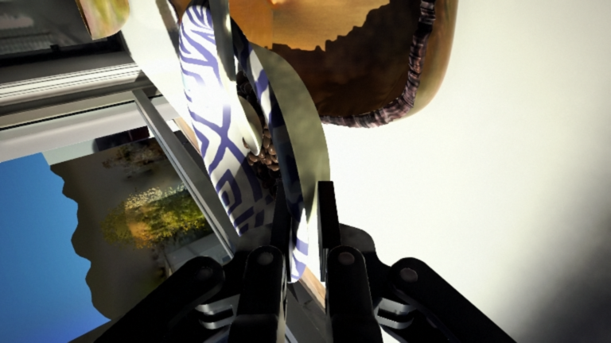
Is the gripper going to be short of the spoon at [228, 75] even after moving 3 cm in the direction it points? No
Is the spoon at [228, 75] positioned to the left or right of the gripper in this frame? Left
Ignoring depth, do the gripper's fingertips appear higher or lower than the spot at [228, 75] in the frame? Lower
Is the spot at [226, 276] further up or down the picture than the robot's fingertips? Down
